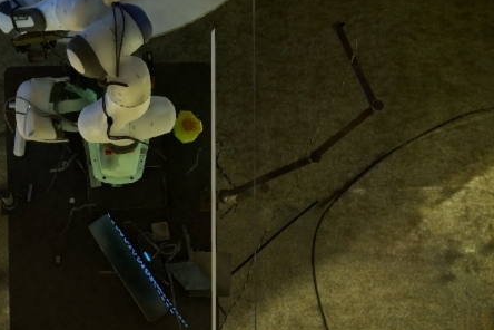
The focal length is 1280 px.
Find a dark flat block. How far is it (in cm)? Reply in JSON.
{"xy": [156, 273], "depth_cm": 368.0}
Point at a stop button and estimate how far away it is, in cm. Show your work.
Position in the image: (185, 123)
Endpoints: (175, 137), (196, 117)
Size in the image = sqrt((196 - 175)^2 + (137 - 117)^2) = 29 px
True size: about 8.4 cm
Depth = focal length * true size / size in the image = 1280 * 8.4 / 29 = 370.8 cm
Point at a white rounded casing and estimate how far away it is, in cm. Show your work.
Position in the image: (29, 90)
Endpoints: (56, 78), (56, 142)
Size in the image = 142 - 78 = 64 px
True size: about 18.0 cm
Depth = focal length * true size / size in the image = 1280 * 18.0 / 64 = 360.0 cm
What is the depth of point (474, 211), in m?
4.620
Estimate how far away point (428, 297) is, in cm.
457.5
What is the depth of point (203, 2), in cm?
383.8
